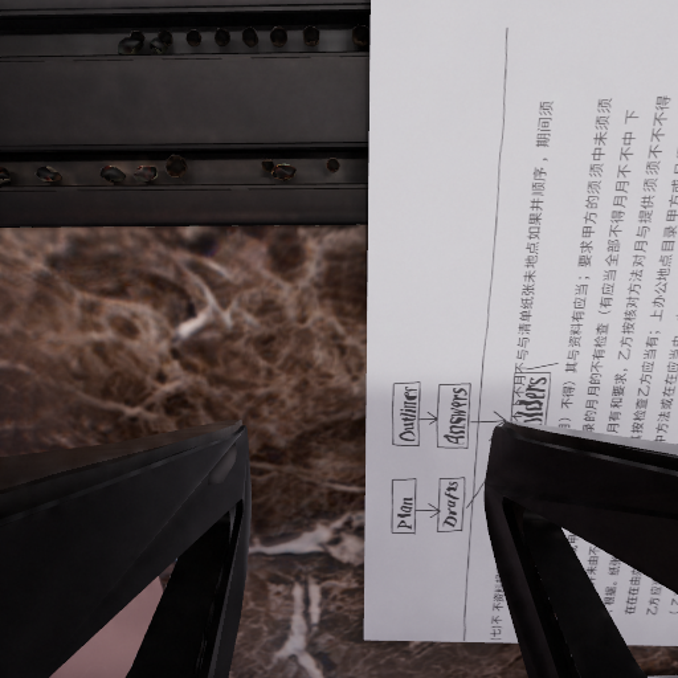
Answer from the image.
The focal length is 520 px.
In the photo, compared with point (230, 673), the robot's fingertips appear higher.
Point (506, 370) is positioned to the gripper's right.
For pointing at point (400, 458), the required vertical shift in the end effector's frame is down.
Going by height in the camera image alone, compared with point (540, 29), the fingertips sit lower.
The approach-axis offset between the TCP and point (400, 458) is 0.058 meters.
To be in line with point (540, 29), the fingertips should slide 0.041 meters right.
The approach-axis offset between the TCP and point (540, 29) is 0.057 meters.
